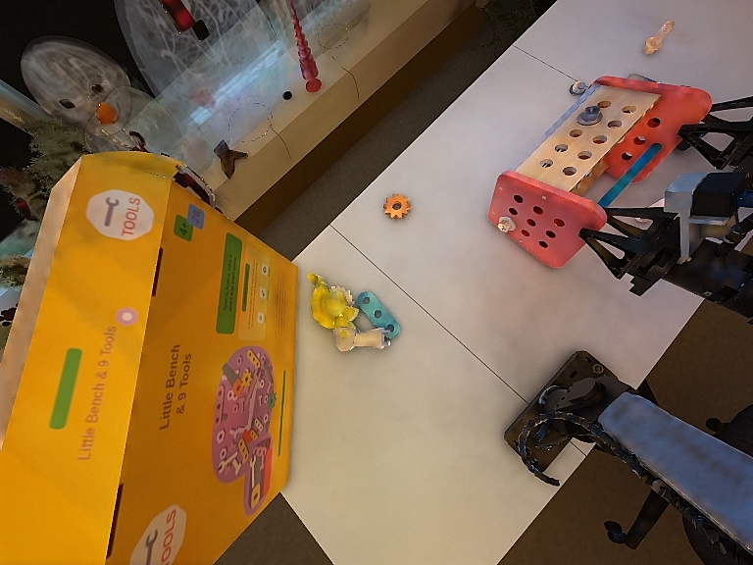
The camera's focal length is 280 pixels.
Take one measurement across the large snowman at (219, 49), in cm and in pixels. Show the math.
Real size ≈ 42.9 cm
Endpoints: (149, 87), (269, 23)
Apparent size = √((269 − 149)² + (87 − 23)²) = 136 px
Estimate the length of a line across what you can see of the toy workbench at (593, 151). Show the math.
Real size ≈ 15.2 cm
Endpoints: (559, 117), (627, 185)
Apparent size = √((627 − 559)² + (185 − 117)²) = 96 px
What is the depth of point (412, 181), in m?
0.583
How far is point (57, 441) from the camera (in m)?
0.200
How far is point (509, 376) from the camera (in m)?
0.479
